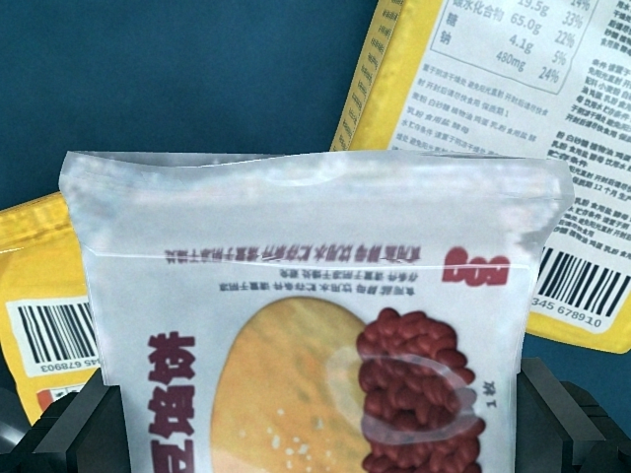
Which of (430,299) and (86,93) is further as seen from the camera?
(86,93)

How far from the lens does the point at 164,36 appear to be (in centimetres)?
26.1

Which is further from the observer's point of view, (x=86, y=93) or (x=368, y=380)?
(x=86, y=93)

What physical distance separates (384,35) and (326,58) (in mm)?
37

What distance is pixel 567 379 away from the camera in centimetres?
28.8

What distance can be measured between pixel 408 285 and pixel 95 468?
61 millimetres

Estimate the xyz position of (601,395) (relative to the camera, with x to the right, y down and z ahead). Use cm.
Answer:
(11.4, 6.3, 29.0)

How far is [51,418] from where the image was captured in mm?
131

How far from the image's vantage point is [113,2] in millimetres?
259

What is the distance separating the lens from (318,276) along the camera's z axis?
12.8cm

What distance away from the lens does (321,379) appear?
0.434 ft

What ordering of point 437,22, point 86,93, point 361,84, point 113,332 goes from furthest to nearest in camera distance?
point 86,93 → point 361,84 → point 437,22 → point 113,332

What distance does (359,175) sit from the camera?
0.139 metres

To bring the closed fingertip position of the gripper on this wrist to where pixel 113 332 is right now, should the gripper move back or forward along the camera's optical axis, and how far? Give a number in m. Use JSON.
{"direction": "back", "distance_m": 0.019}

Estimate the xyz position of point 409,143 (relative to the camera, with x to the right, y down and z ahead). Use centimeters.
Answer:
(2.6, -2.5, 20.0)

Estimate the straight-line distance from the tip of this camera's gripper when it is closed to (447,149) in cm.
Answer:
8.4

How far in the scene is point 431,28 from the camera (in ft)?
0.625

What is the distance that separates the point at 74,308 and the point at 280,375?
0.119 m

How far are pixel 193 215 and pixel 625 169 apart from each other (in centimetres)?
12.5

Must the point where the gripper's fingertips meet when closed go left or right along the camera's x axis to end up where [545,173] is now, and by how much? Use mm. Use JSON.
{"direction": "right", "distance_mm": 44}

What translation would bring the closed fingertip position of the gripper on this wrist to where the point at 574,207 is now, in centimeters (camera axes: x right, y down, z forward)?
(7.1, -4.2, 5.4)

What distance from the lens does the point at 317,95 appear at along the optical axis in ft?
0.871

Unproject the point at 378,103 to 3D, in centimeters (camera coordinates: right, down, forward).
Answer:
(1.7, -3.6, 19.7)

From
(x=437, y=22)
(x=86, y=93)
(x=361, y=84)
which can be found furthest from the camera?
(x=86, y=93)

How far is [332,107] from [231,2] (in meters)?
0.052

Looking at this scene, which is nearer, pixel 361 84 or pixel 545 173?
pixel 545 173

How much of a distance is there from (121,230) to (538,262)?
7.4 centimetres
